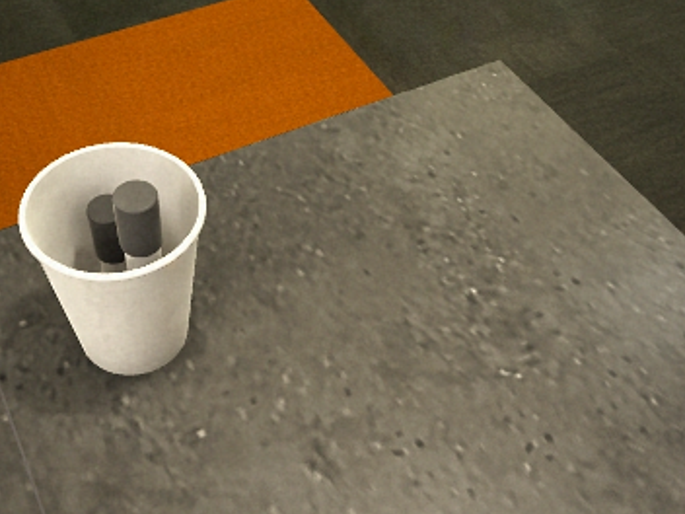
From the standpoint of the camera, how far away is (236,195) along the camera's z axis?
0.495 m

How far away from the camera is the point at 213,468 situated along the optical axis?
0.384 metres

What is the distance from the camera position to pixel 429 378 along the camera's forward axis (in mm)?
427

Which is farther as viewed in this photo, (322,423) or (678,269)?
(678,269)

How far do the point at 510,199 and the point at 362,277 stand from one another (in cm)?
11.0

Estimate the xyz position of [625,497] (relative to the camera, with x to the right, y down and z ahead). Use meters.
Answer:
(0.128, 0.110, 0.397)

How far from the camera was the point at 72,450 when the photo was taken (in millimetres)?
382

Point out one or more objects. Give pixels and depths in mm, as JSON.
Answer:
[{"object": "pen", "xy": [139, 213], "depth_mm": 335}]

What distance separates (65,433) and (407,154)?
0.267m

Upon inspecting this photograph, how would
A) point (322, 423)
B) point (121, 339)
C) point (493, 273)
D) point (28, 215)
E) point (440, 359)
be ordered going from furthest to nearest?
point (493, 273), point (440, 359), point (322, 423), point (121, 339), point (28, 215)

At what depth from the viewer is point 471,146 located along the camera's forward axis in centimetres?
53.9

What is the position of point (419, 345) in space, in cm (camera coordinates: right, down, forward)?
(3.9, 4.6, 43.9)

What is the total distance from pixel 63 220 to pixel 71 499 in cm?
12.8

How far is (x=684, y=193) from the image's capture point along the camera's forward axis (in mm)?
1955

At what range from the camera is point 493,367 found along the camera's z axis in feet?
1.429

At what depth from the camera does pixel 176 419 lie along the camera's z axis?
1.305ft

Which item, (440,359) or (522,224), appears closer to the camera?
(440,359)

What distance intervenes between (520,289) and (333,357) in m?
0.113
